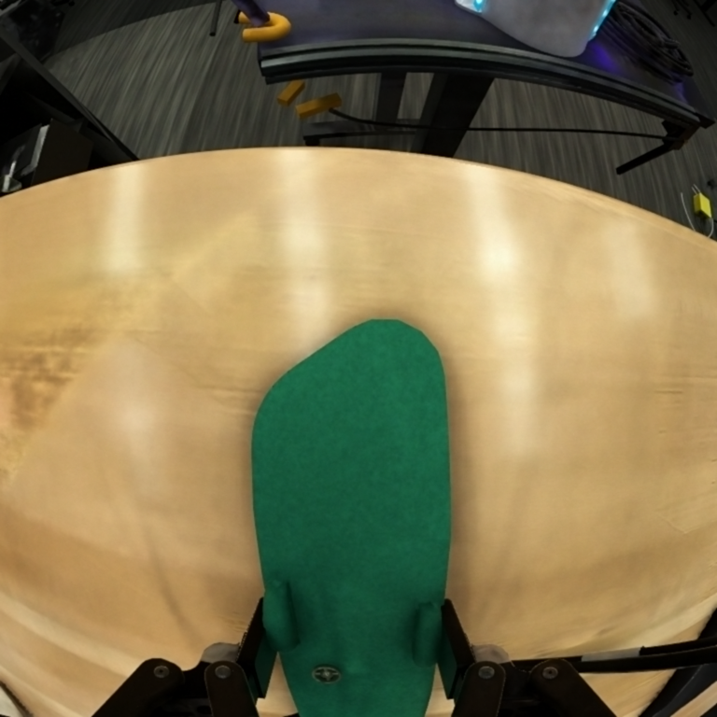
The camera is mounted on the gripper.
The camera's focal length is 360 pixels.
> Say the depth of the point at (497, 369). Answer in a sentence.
It's 13.3 cm away.
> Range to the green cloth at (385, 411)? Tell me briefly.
About 11.5 cm.
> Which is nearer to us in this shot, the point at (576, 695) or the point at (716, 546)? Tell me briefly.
Going with the point at (576, 695).
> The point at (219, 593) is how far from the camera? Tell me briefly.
Close to 12.9 cm.
